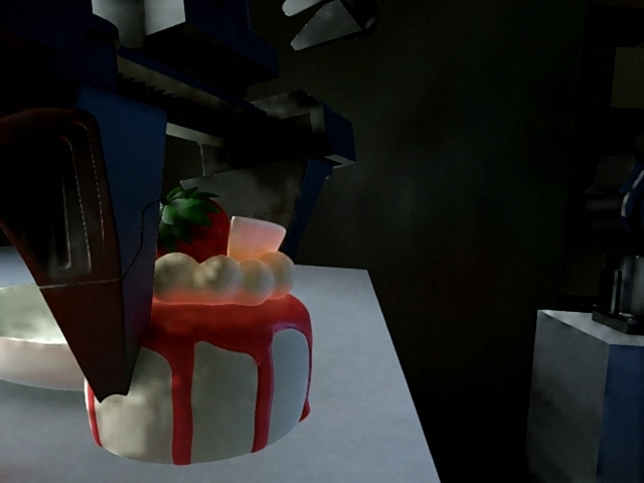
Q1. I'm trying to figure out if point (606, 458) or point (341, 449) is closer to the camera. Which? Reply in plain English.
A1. Between point (606, 458) and point (341, 449), the one more in the foreground is point (341, 449).

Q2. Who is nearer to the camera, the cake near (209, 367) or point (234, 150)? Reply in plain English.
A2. In this photo, of the cake near (209, 367) and point (234, 150), the one closer to the camera is the cake near (209, 367).

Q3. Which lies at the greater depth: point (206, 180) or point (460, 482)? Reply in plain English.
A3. Out of point (206, 180) and point (460, 482), the one further from the camera is point (460, 482).

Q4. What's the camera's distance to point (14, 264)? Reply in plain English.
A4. The image puts point (14, 264) at a depth of 61.4 cm.

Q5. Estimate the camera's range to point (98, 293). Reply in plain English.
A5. The estimated depth of point (98, 293) from the camera is 11.1 cm.

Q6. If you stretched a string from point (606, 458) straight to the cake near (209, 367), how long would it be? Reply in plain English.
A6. distance from point (606, 458) to the cake near (209, 367) is roughly 41.8 cm

